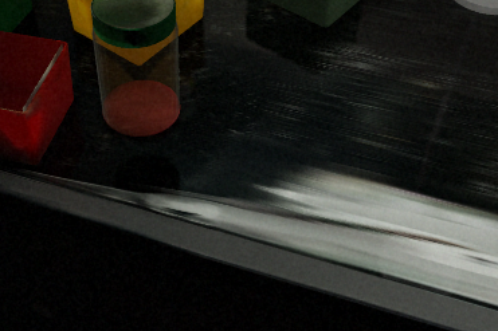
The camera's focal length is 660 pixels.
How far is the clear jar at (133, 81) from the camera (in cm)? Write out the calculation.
Physical span ≈ 9.0 cm
Opposite edges: (99, 84), (179, 77)
Span in pixels = sqrt((179 - 99)^2 + (84 - 77)^2) = 80 px
Distance = focal length * physical span / span in pixels = 660 * 9.0 / 80 = 74.2 cm
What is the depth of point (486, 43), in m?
0.893
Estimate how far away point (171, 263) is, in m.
0.681
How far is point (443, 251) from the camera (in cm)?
65.7
